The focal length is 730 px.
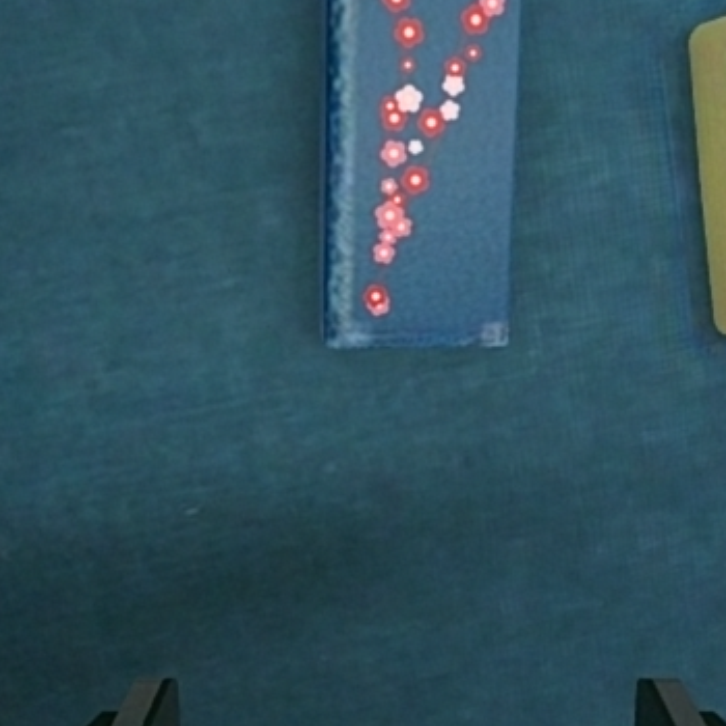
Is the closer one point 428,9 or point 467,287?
point 428,9

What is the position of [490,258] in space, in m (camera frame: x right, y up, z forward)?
(0.037, 0.031, 0.205)

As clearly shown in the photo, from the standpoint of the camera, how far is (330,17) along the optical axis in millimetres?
184

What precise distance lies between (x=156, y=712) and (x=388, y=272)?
115 millimetres

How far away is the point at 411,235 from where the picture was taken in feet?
0.659

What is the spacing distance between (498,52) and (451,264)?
60 millimetres

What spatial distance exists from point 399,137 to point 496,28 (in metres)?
0.040

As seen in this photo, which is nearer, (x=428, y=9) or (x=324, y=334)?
(x=428, y=9)

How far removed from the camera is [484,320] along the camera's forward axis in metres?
0.210

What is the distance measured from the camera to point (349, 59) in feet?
0.609

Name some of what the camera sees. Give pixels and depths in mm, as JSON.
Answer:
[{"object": "long blue box", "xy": [388, 77], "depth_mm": 188}]

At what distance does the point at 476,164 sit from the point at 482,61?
0.028 metres

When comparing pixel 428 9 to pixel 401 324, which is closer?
pixel 428 9

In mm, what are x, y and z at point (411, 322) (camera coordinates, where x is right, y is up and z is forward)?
(14, 13, 208)

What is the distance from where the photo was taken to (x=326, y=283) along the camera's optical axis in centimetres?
20.5

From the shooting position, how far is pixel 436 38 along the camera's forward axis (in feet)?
0.611

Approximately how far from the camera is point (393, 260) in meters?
0.202

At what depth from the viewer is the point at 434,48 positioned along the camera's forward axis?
0.187 metres
